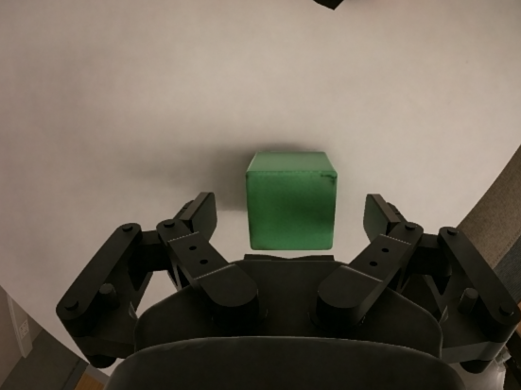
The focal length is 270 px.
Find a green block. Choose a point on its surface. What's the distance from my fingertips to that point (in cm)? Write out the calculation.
Where the fingertips would meet: pixel (290, 204), depth ≈ 15.6 cm
Green block: pixel (289, 195), depth ≈ 13.8 cm
Ahead = object depth - fingertip depth = 13.8 - 15.6 = -1.8 cm
Right of the fingertips ≈ 0.0 cm
Down from the fingertips ≈ -0.6 cm
Total distance = √(ahead² + right² + down²) = √((-1.8)² + 0.0² + (-0.6)²) = 1.9 cm
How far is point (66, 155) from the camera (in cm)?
17.6
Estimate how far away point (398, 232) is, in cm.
10.1
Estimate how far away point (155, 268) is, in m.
0.101
